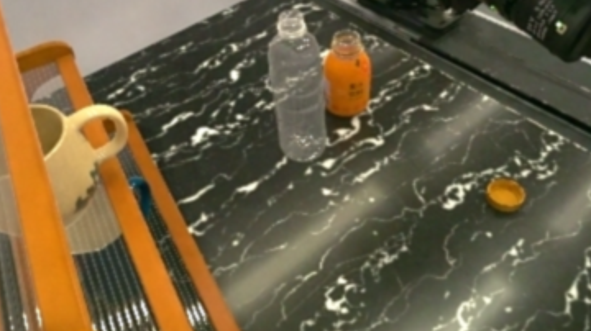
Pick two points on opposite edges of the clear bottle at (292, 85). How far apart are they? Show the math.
Physical size ~ 6.2 cm
Edge pixels: (270, 88), (323, 83)
Size in pixels = sqrt((323 - 270)**2 + (88 - 83)**2) = 53 px
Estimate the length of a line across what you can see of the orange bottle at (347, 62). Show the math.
Physical size ~ 12.2 cm
Edge pixels: (347, 29), (347, 116)
Size in pixels = 116 - 29 = 87 px
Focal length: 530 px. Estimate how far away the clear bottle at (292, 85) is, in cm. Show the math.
Distance from the camera = focal length * physical size / size in pixels = 530 * 6.2 / 53 = 62.0 cm
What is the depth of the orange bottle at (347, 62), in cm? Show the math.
Distance from the camera = focal length * physical size / size in pixels = 530 * 12.2 / 87 = 74.3 cm
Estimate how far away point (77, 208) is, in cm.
44.1
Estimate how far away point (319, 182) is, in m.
0.68
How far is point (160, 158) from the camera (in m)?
0.74
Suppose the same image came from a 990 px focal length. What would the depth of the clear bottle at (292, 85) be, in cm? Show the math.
Distance from the camera = focal length * physical size / size in pixels = 990 * 6.2 / 53 = 115.8 cm
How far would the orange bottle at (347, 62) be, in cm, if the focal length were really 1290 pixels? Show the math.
Distance from the camera = focal length * physical size / size in pixels = 1290 * 12.2 / 87 = 180.9 cm
